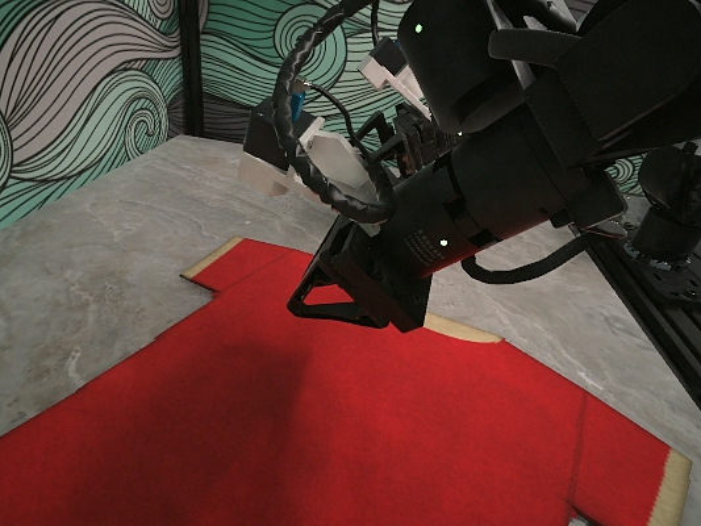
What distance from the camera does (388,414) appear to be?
30.6cm

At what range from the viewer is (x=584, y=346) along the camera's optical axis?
1.360 ft

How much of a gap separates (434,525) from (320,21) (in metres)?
0.282

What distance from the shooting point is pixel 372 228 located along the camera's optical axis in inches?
9.26

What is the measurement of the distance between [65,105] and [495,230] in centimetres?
59.5

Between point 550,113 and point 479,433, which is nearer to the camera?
point 550,113

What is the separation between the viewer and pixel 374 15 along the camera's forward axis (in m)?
0.522

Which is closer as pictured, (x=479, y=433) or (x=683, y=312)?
(x=479, y=433)

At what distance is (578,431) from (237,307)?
29.0 centimetres

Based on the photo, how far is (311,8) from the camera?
2.471 ft

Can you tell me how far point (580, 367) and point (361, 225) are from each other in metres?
0.274

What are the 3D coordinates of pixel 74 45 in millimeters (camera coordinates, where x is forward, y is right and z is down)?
(542, -369, -290)

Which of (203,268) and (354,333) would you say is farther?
(203,268)

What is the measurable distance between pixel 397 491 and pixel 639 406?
228 millimetres

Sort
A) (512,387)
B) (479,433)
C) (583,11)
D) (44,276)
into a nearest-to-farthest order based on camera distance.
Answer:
(479,433), (512,387), (44,276), (583,11)

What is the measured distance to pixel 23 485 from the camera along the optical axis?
0.744 feet

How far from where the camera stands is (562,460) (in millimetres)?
295

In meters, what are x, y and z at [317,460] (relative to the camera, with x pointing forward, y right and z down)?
(0.268, -0.021, 0.126)

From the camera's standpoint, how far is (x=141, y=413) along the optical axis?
0.908ft

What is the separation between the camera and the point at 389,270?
0.788ft

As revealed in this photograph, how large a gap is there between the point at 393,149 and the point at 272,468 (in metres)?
0.328

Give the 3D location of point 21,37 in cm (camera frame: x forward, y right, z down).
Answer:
(46.5, -38.0, -26.0)

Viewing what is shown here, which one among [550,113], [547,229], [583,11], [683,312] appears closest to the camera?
[550,113]
